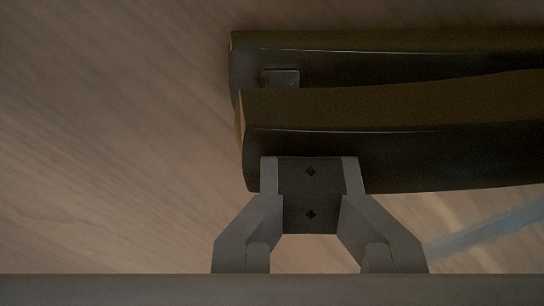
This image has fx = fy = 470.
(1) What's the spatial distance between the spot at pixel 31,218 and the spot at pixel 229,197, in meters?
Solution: approx 0.105 meters
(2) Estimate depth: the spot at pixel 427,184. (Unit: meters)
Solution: 0.154 meters or so.
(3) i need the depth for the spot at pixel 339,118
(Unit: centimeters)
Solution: Roughly 14.0 centimeters from the viewpoint.
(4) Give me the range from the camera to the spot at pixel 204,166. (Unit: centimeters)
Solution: 21.9 centimeters from the camera.
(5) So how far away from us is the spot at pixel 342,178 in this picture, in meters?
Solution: That's 0.133 meters.
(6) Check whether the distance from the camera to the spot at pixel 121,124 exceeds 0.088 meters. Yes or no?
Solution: yes
